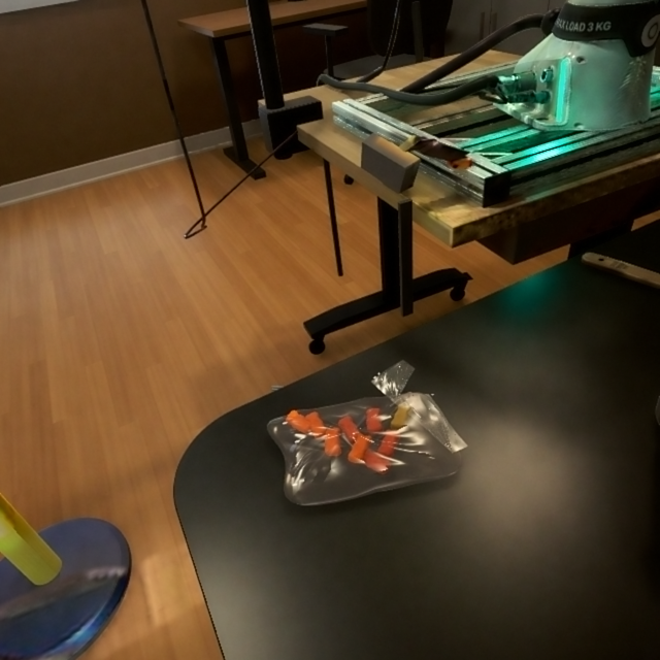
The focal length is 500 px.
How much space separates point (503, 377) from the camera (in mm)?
460

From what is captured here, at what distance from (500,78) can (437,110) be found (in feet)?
0.787

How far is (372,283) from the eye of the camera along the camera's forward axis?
1.849 m

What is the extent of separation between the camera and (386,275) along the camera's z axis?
146.2 centimetres

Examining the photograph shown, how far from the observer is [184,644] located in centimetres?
96.5

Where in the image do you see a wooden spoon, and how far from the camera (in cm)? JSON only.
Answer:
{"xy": [622, 271], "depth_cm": 55.3}

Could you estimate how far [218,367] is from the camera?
1578 mm

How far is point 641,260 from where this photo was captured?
1.900 feet

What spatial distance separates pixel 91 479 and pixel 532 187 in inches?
48.51

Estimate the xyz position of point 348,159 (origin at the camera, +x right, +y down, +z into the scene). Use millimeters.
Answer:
(28, -267, 785)

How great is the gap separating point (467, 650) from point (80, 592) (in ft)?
3.288

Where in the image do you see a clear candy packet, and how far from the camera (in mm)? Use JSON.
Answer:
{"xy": [348, 469], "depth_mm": 380}

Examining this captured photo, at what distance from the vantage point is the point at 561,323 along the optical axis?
1.673 ft

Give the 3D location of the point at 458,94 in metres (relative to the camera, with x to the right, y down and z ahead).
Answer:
(0.182, -0.335, 0.713)

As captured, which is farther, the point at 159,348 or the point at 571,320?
the point at 159,348

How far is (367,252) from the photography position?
6.642 ft

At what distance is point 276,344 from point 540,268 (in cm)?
98.3

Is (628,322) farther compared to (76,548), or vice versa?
(76,548)

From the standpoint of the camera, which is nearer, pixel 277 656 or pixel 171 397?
pixel 277 656
